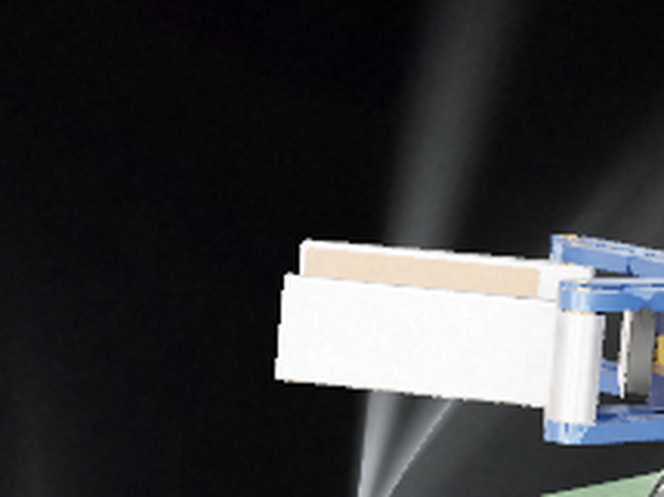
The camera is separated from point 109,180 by 1.77 meters.
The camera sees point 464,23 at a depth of 1.74 meters.
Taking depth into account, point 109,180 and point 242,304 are 0.08 meters apart.
